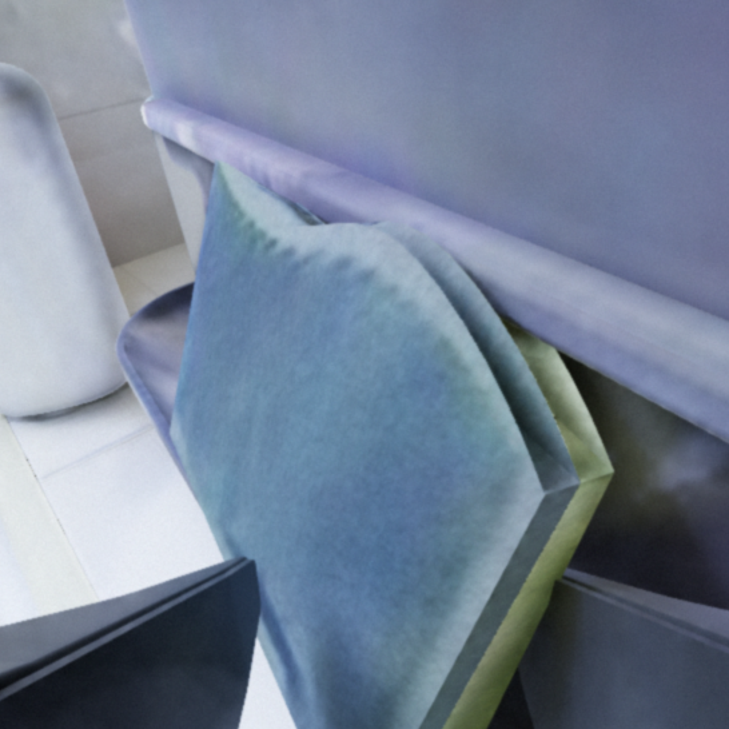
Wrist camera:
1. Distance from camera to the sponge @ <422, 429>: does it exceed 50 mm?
yes
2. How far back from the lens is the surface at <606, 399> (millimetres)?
73 mm
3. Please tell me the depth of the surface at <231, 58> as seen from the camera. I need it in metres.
0.139 m
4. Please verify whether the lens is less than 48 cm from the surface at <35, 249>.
yes
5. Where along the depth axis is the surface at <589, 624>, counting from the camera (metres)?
0.065 m
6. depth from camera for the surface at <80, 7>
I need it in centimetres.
35.0 cm
